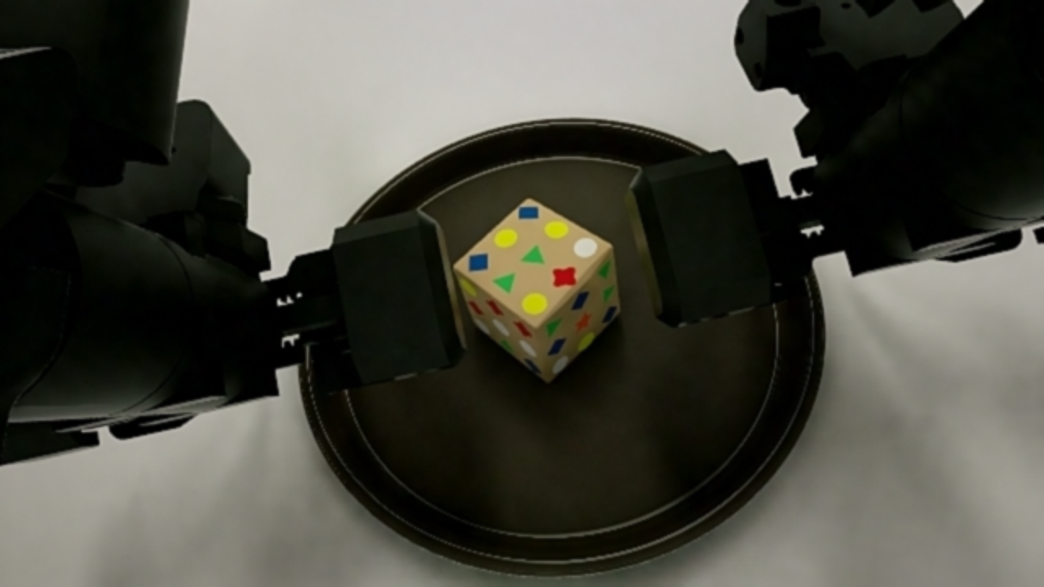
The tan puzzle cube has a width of 0.076 m.
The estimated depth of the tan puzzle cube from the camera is 0.297 m.
